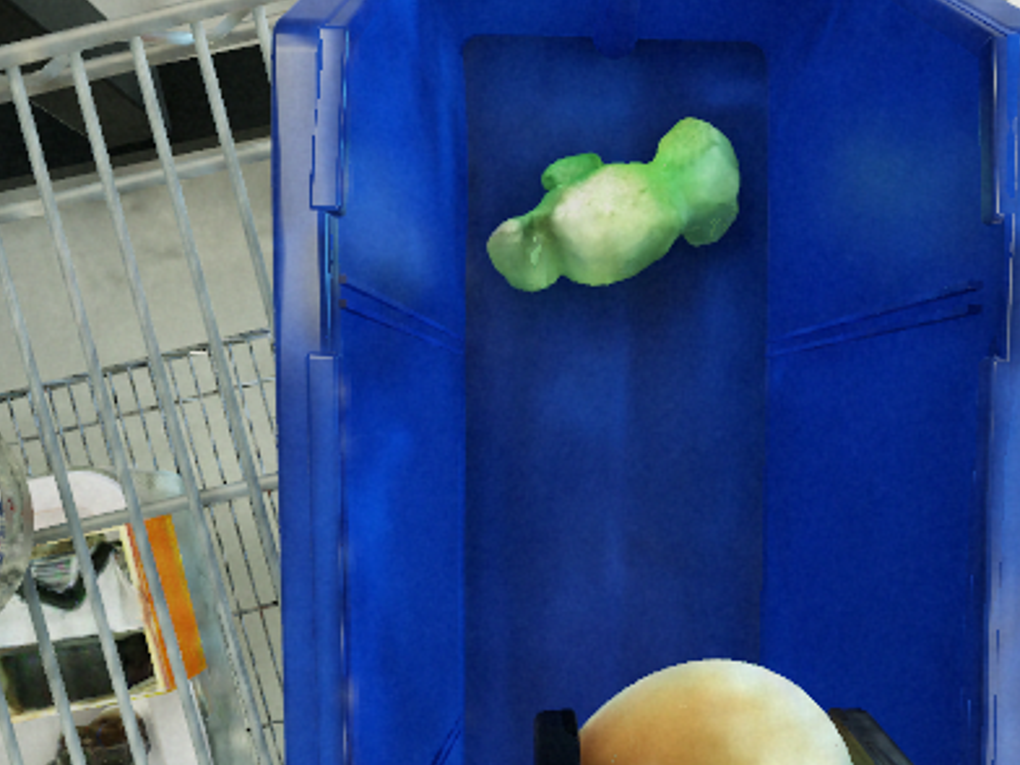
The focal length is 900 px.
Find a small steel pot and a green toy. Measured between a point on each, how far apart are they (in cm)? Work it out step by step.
Small steel pot: at (11, 516), depth ≈ 27.4 cm
Green toy: at (696, 175), depth ≈ 25.8 cm
Difference in the image plane ≈ 22.7 cm
Depth difference = 27.4 − 25.8 = 1.6 cm
Straight-line distance = √(difference in the image plane² + depth difference²) = √(22.7² + 1.6²) = 22.8 cm
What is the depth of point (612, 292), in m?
0.286
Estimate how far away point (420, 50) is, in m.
0.238
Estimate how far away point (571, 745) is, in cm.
14.5
